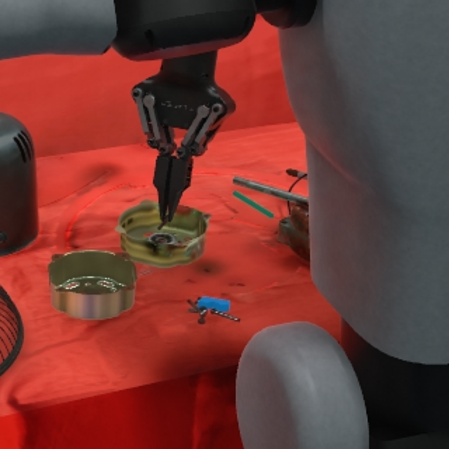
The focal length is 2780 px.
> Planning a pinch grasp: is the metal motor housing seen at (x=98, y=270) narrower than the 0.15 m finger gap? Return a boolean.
true
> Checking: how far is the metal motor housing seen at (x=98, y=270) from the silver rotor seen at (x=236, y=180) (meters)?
around 0.16 m
